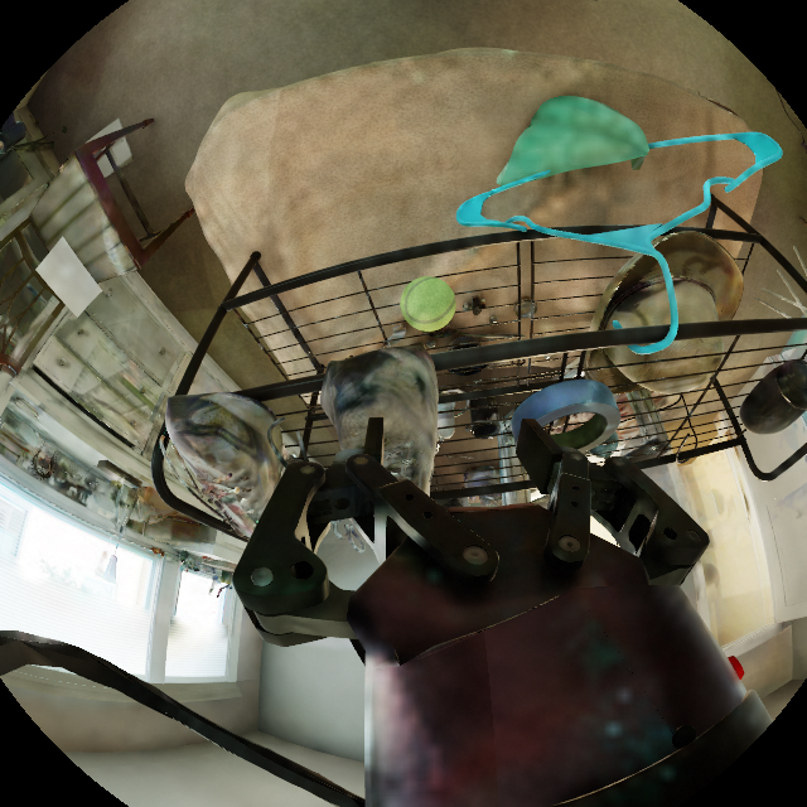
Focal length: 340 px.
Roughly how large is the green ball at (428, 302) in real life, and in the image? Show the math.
Physical span ≈ 6.2 cm
Endpoints: (408, 323), (447, 284)
Span in the image = √((447 − 408)² + (323 − 284)²) = 55 px
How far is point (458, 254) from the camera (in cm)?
47.7
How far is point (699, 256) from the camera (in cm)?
29.1
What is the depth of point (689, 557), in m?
0.070
